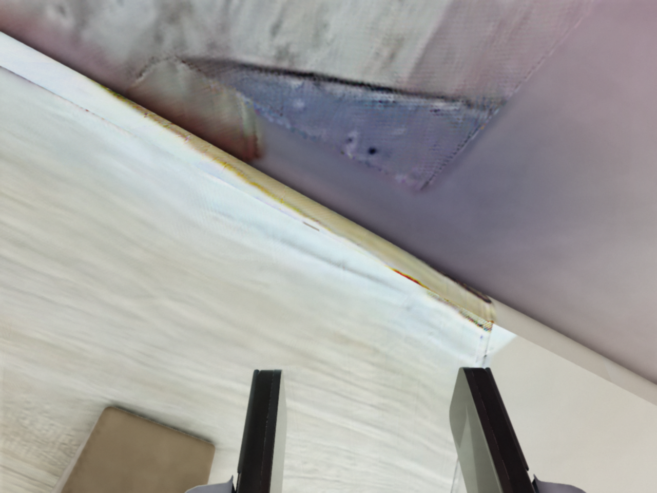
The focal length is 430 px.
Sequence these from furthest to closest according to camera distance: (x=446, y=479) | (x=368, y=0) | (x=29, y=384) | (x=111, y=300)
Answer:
(x=446, y=479) > (x=29, y=384) > (x=111, y=300) > (x=368, y=0)

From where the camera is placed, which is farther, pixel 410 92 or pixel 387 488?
pixel 387 488

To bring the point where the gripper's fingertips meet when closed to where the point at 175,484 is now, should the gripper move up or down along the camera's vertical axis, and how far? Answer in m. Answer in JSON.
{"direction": "down", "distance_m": 0.055}

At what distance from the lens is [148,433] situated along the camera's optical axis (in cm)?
17.3

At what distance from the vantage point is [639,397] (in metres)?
0.171

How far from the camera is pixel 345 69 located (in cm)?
12.3

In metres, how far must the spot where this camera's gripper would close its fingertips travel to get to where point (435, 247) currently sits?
0.064

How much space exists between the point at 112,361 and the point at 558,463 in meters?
0.198

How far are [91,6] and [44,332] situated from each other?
0.109 m

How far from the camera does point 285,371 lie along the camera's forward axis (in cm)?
16.4

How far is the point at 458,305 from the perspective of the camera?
14.6cm

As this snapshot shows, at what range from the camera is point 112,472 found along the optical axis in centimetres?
15.6

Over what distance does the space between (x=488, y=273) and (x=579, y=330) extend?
0.052m

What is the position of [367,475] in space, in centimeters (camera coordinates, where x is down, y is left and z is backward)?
(10.8, -1.8, -20.3)

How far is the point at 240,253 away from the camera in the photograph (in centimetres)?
13.4

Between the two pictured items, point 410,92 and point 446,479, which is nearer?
point 410,92

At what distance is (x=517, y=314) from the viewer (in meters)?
0.168

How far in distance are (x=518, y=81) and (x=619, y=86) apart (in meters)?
0.030

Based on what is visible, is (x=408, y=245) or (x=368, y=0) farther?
(x=408, y=245)

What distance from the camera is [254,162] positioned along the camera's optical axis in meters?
0.138

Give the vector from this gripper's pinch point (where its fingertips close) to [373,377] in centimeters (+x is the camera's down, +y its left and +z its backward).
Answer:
(1.4, -0.7, -5.4)

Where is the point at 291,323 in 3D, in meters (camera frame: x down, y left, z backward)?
(0.027, 0.013, -0.150)

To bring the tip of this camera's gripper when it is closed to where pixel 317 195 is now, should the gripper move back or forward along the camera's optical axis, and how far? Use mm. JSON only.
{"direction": "forward", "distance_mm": 33}

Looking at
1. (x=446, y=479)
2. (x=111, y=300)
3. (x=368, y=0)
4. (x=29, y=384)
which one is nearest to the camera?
(x=368, y=0)

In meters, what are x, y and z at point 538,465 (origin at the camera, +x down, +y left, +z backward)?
(0.101, -0.096, -0.197)

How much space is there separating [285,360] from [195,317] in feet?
0.121

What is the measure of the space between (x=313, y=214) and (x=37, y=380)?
12.9cm
